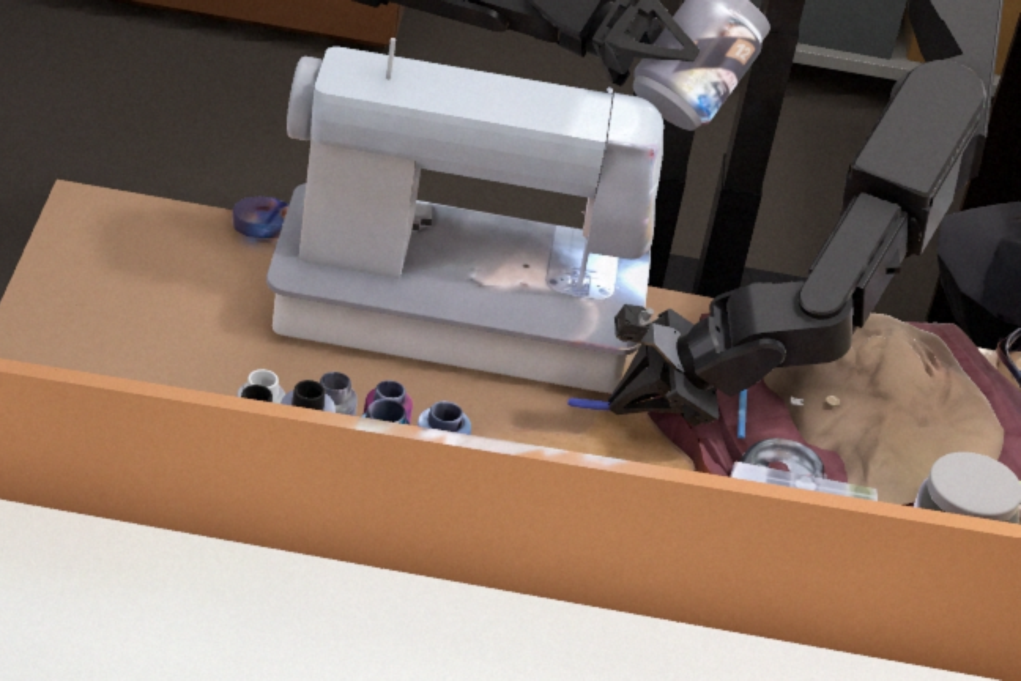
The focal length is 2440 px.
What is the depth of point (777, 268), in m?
3.888
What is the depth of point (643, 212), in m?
2.322
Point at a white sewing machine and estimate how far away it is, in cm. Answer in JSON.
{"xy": [536, 282], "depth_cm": 243.7}
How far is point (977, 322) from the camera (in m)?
2.939
